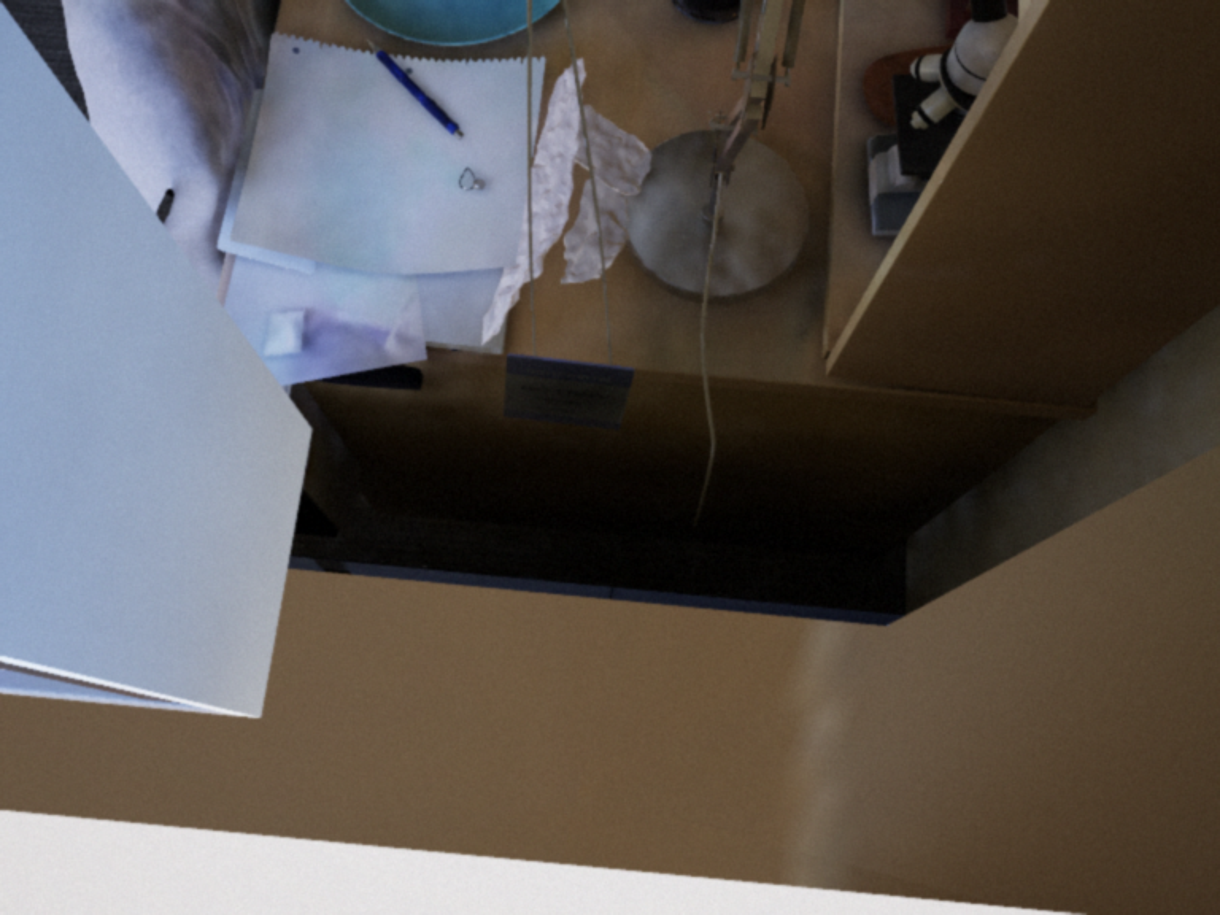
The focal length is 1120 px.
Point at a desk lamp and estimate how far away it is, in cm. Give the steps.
Pixel: (750, 229)
Opposite edges: (637, 265), (797, 261)
Span in pixels = √((797 - 637)² + (265 - 261)²) = 160 px
True span ≈ 14.9 cm
Distance = focal length × true span / span in pixels = 1120 × 14.9 / 160 = 104.3 cm
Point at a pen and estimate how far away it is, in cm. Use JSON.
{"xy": [429, 104], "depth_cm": 107.4}
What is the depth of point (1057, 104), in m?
0.62
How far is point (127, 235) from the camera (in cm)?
60.1
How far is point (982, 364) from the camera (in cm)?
96.8
